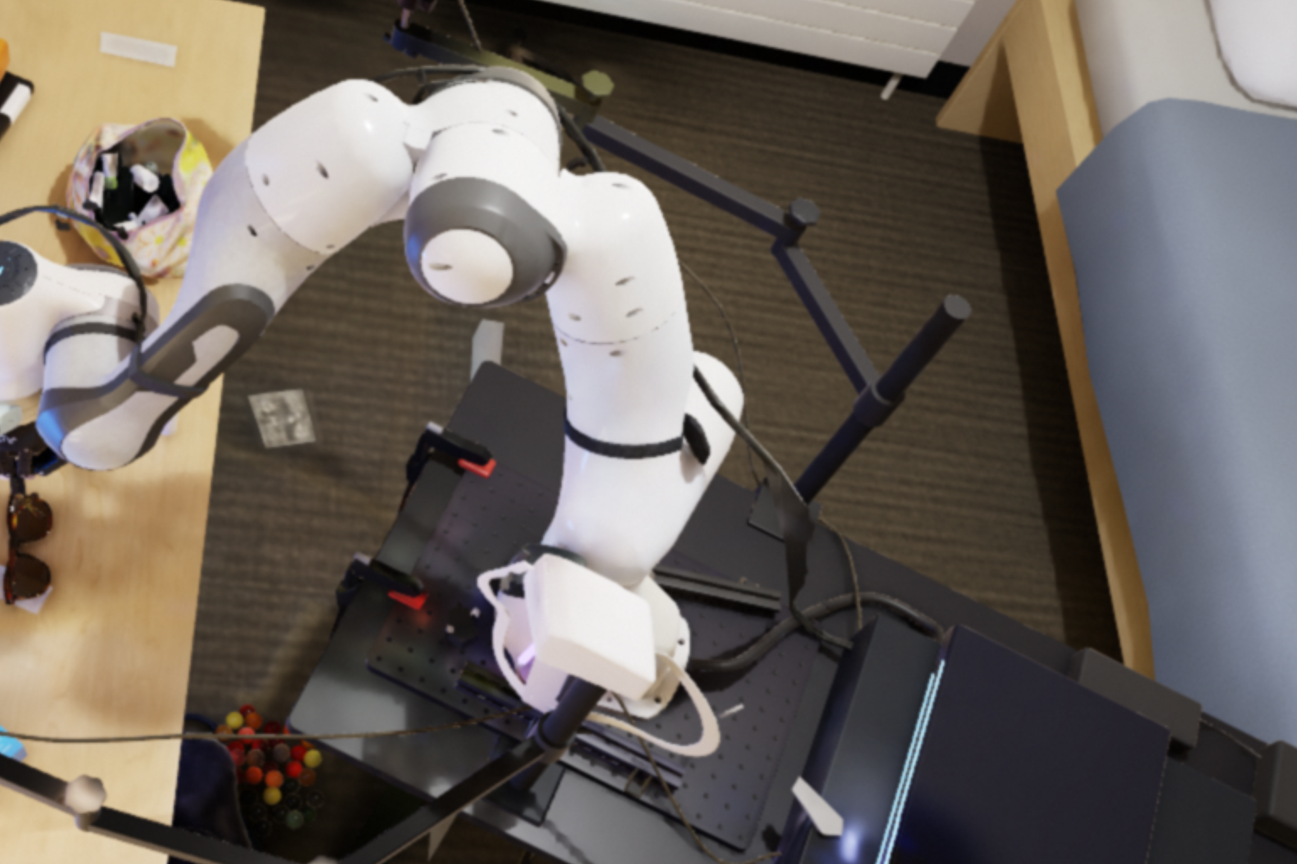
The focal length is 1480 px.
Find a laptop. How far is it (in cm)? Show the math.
Position in the image: (1011, 809)
Opposite edges: (899, 786), (1146, 859)
Span in pixels = sqrt((1146 - 899)^2 + (859 - 786)^2) = 258 px
True span ≈ 28.0 cm
Distance from the camera = focal length * true span / span in pixels = 1480 * 28.0 / 258 = 160.6 cm
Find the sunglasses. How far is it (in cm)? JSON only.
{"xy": [21, 586], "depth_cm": 156.2}
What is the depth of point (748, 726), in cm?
164.3
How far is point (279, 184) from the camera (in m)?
1.11
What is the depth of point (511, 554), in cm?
167.0
